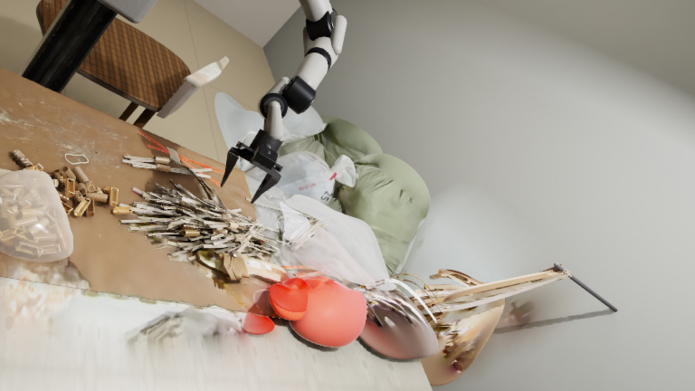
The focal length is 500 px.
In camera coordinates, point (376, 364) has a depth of 1.29m.
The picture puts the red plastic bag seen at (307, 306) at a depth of 1.12m.
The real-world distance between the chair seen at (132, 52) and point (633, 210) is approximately 2.06m.
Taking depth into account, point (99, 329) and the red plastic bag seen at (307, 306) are 0.45m apart.
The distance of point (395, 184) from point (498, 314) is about 0.91m.
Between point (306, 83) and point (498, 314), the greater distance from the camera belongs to point (498, 314).
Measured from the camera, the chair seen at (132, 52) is 1.89m away.
